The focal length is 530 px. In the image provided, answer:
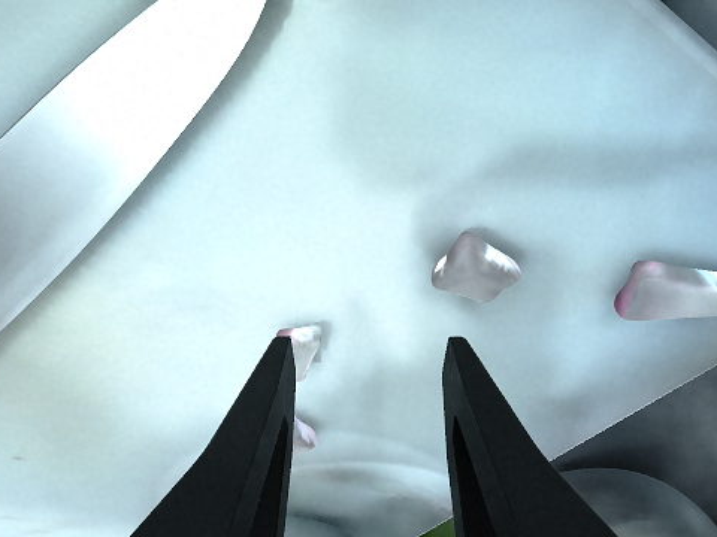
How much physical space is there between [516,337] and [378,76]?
10.9 centimetres

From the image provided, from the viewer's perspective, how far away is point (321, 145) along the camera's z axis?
13.7 cm

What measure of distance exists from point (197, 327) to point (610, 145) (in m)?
0.140

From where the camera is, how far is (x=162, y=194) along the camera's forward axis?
14.7 centimetres

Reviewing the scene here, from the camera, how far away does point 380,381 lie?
8.14 inches

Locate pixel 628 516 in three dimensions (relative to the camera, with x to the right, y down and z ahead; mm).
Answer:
(135, 125, 265)

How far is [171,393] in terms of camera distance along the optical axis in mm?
211

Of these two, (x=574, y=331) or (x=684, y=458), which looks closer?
(x=574, y=331)

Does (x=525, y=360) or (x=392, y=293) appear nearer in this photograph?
(x=392, y=293)

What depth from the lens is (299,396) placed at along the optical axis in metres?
0.213

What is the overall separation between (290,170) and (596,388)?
0.152 m

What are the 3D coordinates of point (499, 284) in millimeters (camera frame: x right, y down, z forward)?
(42, 5, 157)

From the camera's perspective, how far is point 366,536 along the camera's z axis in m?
0.311

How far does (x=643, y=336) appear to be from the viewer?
0.623 ft

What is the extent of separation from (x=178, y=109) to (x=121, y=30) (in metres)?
0.019

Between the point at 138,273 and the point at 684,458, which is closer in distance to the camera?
the point at 138,273

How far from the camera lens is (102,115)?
0.120m
